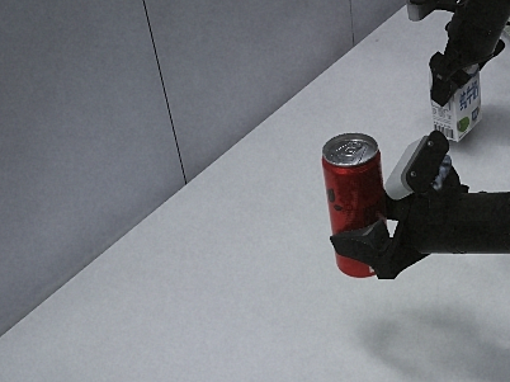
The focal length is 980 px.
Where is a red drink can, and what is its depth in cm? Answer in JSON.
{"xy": [358, 152], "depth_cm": 93.0}
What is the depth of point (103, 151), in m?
1.18
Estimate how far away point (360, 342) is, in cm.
109.7
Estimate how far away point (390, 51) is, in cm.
154.5
